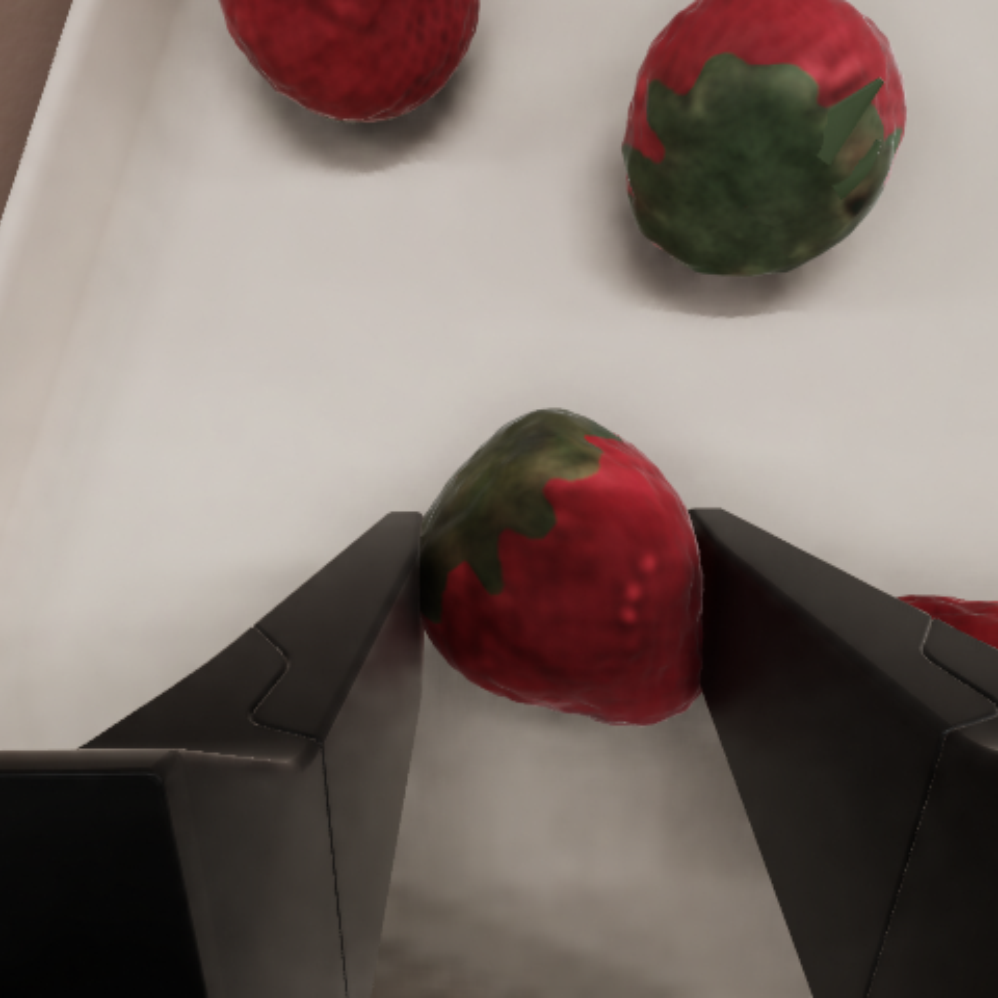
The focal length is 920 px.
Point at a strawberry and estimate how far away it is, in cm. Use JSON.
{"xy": [560, 597], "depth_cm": 8.9}
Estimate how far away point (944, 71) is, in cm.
12.3
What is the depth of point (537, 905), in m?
0.122
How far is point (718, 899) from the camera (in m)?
0.121
